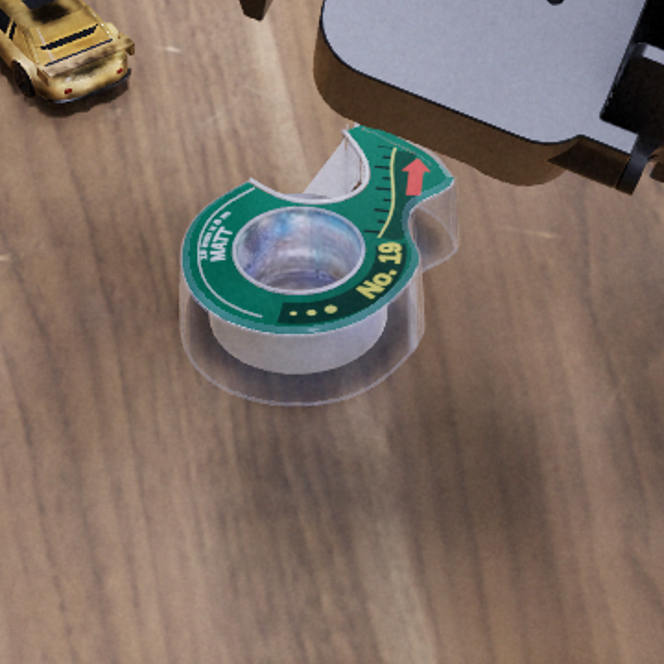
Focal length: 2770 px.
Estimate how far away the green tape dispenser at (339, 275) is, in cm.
65.0
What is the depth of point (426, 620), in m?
0.584
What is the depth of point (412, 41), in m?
0.440
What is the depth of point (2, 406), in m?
0.640
